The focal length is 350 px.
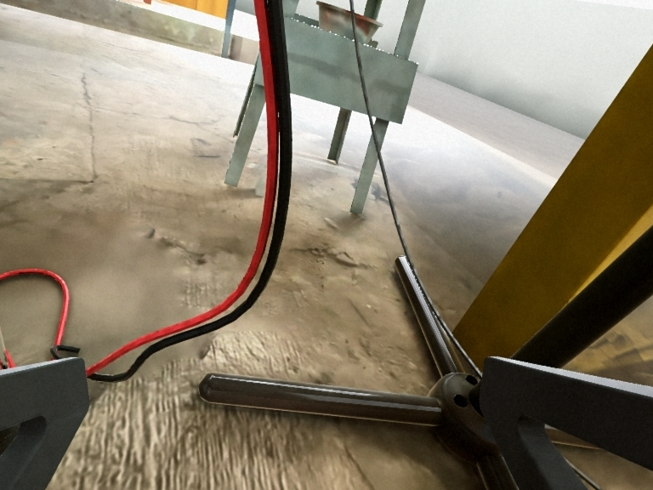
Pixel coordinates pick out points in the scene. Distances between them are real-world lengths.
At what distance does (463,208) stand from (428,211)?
0.651 ft

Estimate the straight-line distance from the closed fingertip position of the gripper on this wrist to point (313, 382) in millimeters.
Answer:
388

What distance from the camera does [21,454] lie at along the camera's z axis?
0.210 feet

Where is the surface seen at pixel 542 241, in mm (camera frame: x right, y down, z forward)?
(293, -5, 504)

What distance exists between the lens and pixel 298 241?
2.331 feet

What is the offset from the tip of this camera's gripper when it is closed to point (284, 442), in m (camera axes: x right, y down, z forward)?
(-0.036, 0.179, 0.285)

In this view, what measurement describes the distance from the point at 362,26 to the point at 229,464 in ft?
2.746

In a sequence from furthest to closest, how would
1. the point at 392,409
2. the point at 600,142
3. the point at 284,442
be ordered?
the point at 600,142
the point at 392,409
the point at 284,442

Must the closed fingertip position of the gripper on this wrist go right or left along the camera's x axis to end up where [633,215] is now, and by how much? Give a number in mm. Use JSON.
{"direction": "right", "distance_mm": 356}

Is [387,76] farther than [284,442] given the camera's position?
Yes

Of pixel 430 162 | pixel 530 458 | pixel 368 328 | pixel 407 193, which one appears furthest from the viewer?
pixel 430 162

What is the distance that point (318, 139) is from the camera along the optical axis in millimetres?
1359

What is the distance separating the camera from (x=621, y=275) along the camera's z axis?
32.1 cm

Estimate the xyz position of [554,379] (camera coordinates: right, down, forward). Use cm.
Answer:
(4.1, 2.4, 6.7)

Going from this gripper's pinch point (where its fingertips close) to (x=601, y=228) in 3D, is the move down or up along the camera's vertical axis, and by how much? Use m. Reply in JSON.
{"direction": "up", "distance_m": 0.054}

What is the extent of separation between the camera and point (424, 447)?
429 mm

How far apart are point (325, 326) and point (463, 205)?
2.951ft

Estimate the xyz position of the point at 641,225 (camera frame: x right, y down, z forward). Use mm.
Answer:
(359, -23, 432)

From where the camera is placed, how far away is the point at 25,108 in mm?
788

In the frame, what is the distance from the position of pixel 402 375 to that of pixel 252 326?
22.7 cm

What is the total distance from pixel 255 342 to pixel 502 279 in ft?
1.244

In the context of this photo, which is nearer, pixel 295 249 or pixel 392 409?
pixel 392 409

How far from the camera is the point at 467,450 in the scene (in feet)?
1.347

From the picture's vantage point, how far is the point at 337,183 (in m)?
1.043

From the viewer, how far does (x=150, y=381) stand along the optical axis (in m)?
0.371

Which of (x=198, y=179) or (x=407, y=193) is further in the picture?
(x=407, y=193)

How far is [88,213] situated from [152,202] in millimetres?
117
